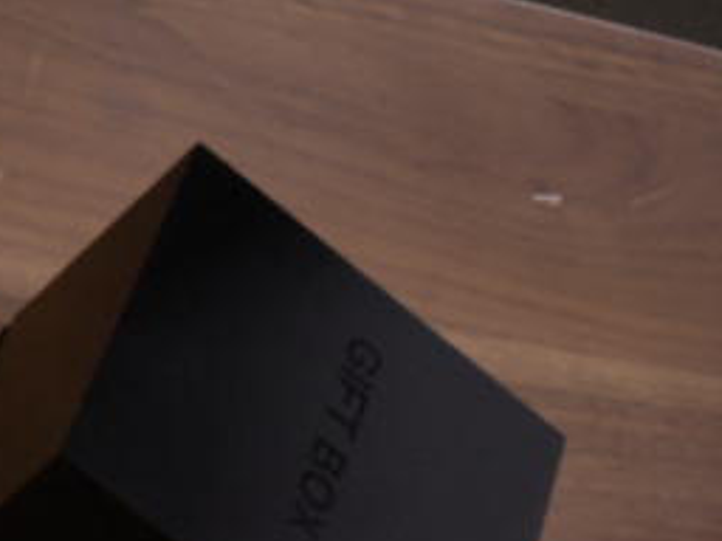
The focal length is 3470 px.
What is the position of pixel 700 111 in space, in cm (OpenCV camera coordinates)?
(8.6, -4.1, 88.8)

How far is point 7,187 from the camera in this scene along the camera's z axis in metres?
0.70

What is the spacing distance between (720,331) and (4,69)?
20.7 cm

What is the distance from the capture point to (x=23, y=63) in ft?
2.37

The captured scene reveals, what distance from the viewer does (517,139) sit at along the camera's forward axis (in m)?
0.83

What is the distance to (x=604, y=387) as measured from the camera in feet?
2.60

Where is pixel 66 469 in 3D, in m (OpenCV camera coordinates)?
(-0.046, 0.031, 0.542)

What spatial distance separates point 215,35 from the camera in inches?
30.35

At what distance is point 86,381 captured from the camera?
558mm

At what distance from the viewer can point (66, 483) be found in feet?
1.78

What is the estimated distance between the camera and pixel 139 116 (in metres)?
0.74

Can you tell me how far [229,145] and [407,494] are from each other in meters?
0.18
